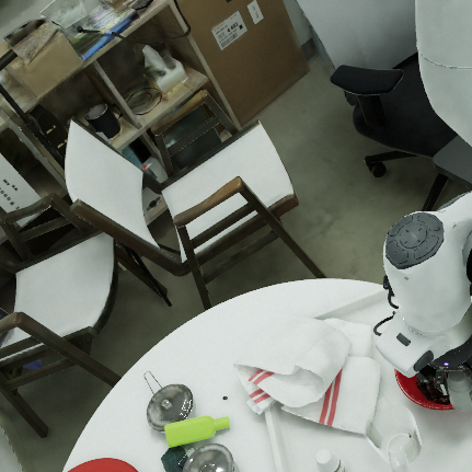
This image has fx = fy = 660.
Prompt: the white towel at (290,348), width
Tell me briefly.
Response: The real-world width of the white towel at (290,348) is close to 0.21 m.

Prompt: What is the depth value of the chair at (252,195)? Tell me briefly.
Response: Relative to the camera, the chair at (252,195) sits at a depth of 1.88 m.

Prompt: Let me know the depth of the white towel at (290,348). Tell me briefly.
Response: The distance between the lens and the white towel at (290,348) is 1.22 m.

